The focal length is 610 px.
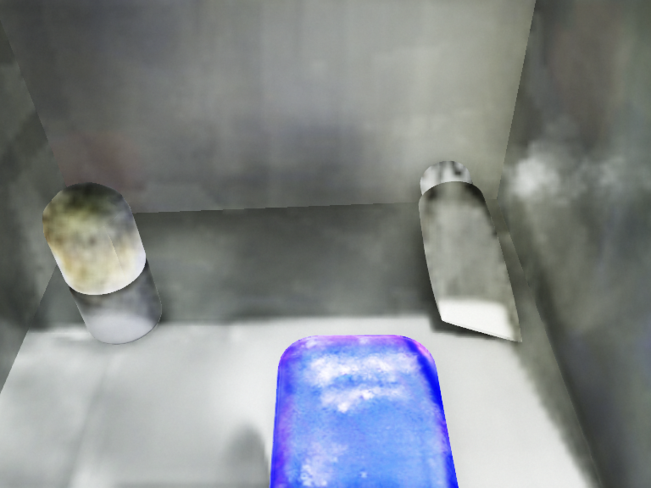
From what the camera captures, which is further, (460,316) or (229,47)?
(229,47)

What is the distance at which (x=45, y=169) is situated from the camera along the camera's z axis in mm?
305

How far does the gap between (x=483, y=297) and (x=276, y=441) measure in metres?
0.11

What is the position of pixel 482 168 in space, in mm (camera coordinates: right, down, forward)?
(84, -40, 326)

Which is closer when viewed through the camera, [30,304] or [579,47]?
[579,47]

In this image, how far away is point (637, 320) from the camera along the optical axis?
7.41 inches

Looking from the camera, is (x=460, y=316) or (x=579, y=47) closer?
(x=579, y=47)

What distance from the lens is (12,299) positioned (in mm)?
269

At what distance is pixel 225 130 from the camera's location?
307 mm

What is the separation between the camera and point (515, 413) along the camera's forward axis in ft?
0.79

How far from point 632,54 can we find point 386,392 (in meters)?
0.14

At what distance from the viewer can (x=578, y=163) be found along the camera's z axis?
22.8 centimetres

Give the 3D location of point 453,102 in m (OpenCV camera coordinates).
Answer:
(0.062, -0.069, 0.299)

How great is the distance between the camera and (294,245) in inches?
12.52

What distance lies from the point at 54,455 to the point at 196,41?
18.3 centimetres

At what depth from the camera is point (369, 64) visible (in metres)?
0.28

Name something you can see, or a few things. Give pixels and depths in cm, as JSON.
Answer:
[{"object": "bottle", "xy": [97, 223], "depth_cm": 23.1}, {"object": "tube", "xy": [459, 292], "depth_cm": 26.3}]

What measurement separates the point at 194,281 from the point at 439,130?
0.14 m
